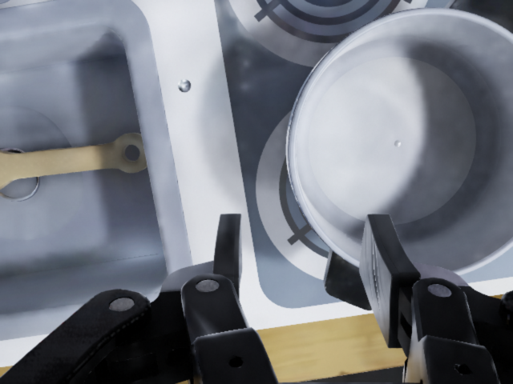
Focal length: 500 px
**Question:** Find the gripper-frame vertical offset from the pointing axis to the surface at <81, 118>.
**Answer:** Down: 16 mm

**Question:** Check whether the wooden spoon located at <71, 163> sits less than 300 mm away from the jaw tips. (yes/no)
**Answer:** Yes

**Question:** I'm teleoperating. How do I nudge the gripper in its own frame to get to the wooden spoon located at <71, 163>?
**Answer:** Left: 143 mm, then down: 43 mm, then forward: 182 mm

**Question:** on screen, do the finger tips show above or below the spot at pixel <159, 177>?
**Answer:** Below

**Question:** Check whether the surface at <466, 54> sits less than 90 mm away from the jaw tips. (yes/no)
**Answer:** No

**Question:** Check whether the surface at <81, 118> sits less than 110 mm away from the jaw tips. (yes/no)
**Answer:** No

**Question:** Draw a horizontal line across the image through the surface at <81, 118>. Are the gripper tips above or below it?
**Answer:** Below

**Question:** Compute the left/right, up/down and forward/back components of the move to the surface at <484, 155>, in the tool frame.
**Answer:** Right: 113 mm, then down: 16 mm, then forward: 123 mm

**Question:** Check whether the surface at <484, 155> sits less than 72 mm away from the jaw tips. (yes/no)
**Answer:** No

